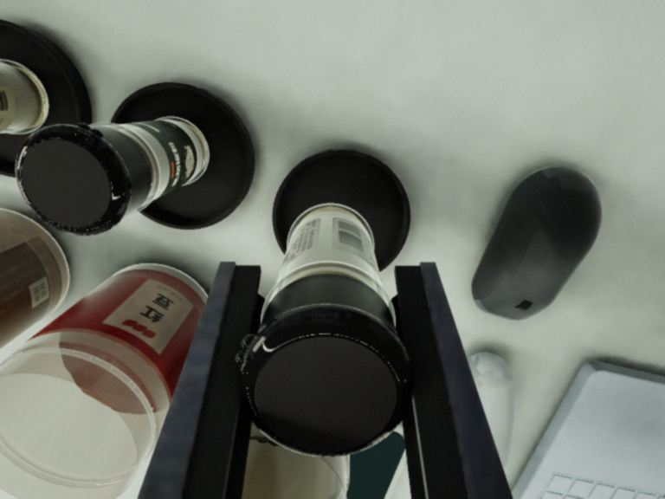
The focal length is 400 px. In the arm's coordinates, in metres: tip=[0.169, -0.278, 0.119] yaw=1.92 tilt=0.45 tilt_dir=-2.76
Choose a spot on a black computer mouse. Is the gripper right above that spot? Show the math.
Black computer mouse: pixel (542, 206)
Spot straight below the gripper: (331, 227)
Offset right in the image ≈ 0.120 m
Offset up in the image ≈ -0.002 m
Image right, in the arm's axes = (cos(yaw), sin(yaw)) = (cos(1.92), sin(1.92)) = (-0.342, 0.940)
Image up, in the arm's axes = (-sin(yaw), cos(yaw)) = (-0.940, -0.342)
Move = offset right × image right + offset up × image up = 0.120 × (-0.342, 0.940) + (-0.002) × (-0.940, -0.342) = (-0.039, 0.113) m
Target = tip + move = (0.169, -0.278) + (-0.039, 0.113) = (0.130, -0.165) m
Length of the move = √((-0.039)² + 0.113²) = 0.120 m
Lined up (within 0.02 m)? 0.120 ≥ 0.02, so no
